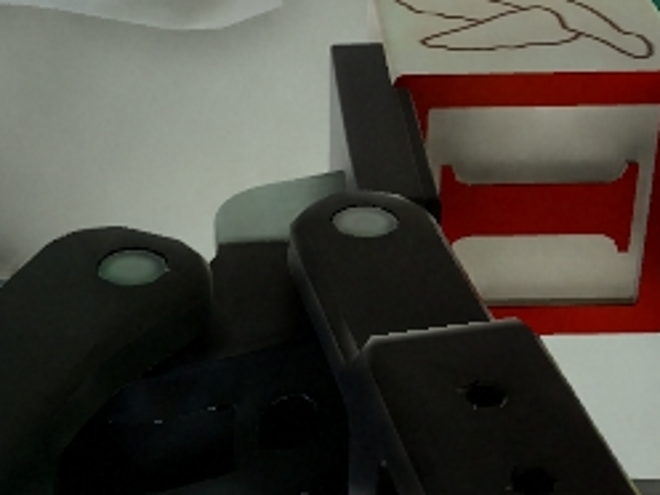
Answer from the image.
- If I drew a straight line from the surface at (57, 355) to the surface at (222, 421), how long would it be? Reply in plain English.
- Straight line: 2.0 cm.
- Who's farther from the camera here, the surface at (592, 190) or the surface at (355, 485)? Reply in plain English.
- The farther one is the surface at (592, 190).
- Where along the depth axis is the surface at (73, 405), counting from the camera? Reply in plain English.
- 10.6 cm from the camera.
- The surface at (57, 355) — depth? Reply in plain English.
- It's 10.8 cm away.
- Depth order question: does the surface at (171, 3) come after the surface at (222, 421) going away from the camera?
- yep
